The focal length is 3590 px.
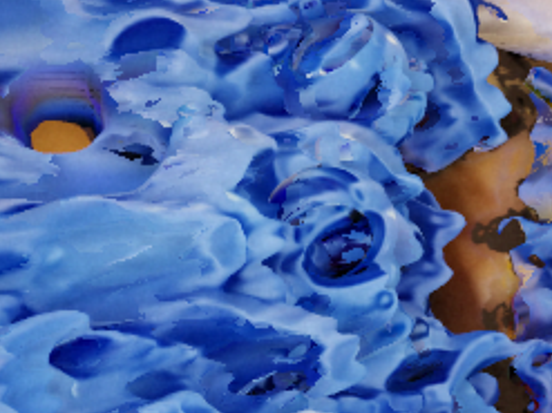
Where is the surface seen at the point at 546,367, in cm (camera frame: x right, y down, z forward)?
(12.2, 7.3, 162.5)

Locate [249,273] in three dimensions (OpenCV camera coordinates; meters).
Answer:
(-0.012, 0.029, 1.548)

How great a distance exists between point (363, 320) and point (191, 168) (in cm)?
10.2

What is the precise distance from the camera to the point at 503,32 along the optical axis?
1.671m

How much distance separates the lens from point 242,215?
153.9 centimetres

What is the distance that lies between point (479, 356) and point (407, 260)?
0.056m

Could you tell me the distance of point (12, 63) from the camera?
166.7 centimetres

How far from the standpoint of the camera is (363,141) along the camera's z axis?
5.308 ft

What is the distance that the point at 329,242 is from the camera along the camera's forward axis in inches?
62.75

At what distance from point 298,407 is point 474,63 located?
209mm

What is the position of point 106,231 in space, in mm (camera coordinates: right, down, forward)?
(-73, 11, 1548)

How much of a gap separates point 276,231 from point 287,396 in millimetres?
71

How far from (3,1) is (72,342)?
0.714 ft

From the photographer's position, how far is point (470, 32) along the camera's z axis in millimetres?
1661

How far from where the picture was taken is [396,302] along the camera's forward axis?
1.569 meters

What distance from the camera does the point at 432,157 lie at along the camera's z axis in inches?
65.99

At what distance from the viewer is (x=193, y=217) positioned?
60.25 inches

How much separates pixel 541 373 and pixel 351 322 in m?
0.104
